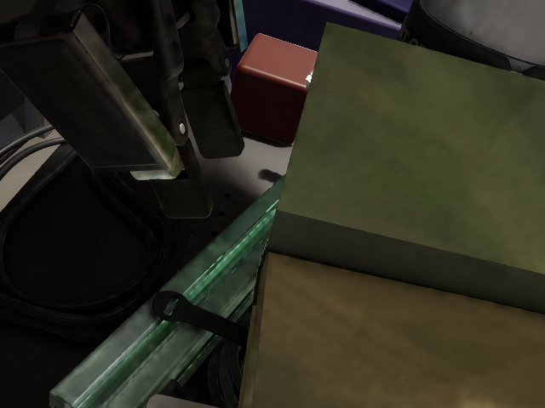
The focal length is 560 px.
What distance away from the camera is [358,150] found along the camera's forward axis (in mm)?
315

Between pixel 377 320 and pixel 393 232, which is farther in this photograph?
pixel 393 232

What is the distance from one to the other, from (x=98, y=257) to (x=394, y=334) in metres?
0.215

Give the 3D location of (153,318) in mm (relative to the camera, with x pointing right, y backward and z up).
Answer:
(-65, -307, -62)

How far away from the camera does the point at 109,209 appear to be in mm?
440

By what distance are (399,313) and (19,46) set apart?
9.34 inches

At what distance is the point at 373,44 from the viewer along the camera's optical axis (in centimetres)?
29.7

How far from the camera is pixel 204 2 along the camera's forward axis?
223 mm

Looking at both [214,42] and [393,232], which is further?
[393,232]

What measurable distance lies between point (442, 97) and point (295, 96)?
23.4 centimetres

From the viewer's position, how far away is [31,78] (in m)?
0.164

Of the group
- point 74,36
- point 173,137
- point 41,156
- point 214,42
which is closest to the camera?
point 74,36

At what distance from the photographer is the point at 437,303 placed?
33.1cm

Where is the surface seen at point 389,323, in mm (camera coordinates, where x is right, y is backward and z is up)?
(63, -305, -65)

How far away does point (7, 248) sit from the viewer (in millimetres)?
384

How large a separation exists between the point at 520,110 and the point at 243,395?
0.210 meters

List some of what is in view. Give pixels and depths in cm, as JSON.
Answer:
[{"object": "black cable strap", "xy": [220, 323], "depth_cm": 31.4}, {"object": "cable coil", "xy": [48, 310], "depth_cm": 34.0}]

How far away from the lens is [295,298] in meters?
0.304
